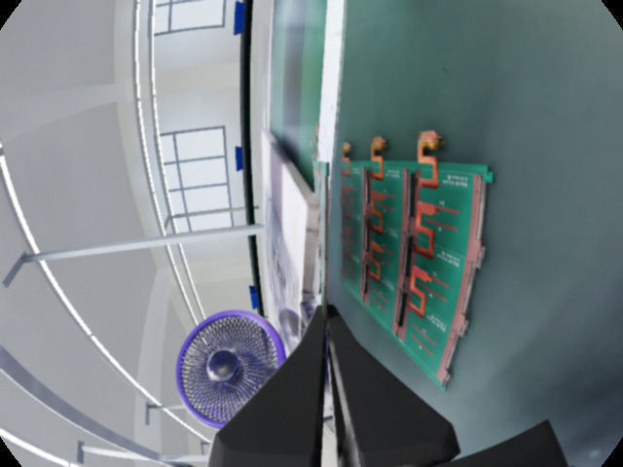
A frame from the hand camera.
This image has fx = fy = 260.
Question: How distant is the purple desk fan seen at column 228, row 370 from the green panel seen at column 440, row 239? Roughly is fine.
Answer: 9 in

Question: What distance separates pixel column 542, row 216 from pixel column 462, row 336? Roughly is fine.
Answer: 3 in

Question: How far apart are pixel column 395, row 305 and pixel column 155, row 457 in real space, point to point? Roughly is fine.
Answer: 56 in

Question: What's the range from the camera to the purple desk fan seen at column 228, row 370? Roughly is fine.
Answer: 9 in

